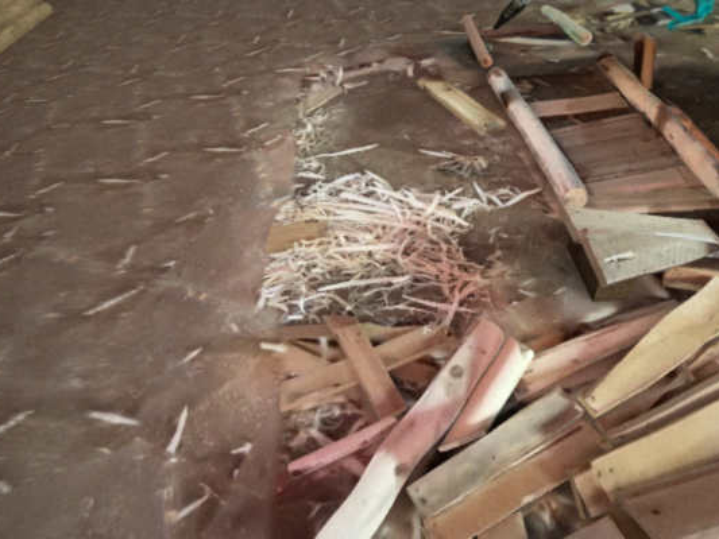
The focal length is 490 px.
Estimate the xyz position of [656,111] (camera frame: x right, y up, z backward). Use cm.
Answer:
(57.3, 30.7, -97.3)

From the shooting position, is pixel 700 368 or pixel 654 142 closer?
pixel 700 368

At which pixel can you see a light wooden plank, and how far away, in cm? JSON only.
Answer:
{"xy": [483, 125], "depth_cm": 108.6}

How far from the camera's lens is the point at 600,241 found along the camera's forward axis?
0.697 m

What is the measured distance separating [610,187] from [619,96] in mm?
361

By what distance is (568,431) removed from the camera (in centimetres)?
58.6

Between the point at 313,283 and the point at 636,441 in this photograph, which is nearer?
the point at 636,441

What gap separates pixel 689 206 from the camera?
80.2 centimetres

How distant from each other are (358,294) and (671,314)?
43.6 cm

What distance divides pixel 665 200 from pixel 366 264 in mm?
501

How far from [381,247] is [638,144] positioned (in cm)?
53.2

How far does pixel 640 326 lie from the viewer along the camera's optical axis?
68.3 centimetres

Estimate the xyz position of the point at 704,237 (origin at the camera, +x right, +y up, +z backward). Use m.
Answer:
(0.505, 0.046, -0.740)

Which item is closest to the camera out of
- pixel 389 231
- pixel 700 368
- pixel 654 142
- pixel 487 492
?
pixel 487 492

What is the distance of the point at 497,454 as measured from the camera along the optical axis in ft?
1.892

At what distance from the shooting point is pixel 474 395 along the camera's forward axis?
0.627m

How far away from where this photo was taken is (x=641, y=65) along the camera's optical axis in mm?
1077

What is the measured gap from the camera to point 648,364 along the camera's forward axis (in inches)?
24.59
